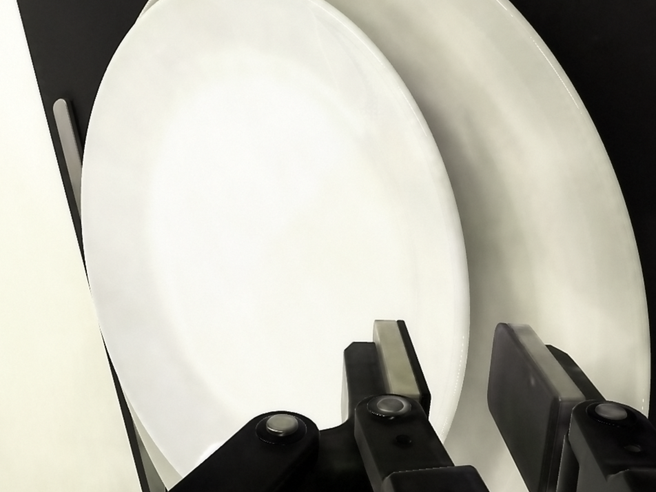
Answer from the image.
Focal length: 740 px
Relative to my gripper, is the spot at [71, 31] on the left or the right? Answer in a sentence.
To center on the spot at [71, 31], the arm must translate left.

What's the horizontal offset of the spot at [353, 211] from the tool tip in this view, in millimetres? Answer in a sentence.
The horizontal offset in the image from the tool tip to the spot at [353, 211] is 17 mm left.

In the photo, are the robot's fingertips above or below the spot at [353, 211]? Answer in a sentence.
In the photo, the robot's fingertips are below the spot at [353, 211].

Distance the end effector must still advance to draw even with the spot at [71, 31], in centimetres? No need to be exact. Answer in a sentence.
Along where the gripper points, the separation between its tips and the spot at [71, 31] is 22 cm.

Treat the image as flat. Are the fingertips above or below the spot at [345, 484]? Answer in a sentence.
In the image, the fingertips are above the spot at [345, 484].

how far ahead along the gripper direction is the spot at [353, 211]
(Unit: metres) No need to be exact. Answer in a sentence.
Counting only the direction the gripper points, the spot at [353, 211] is ahead of the jaw tips by 0.07 m.

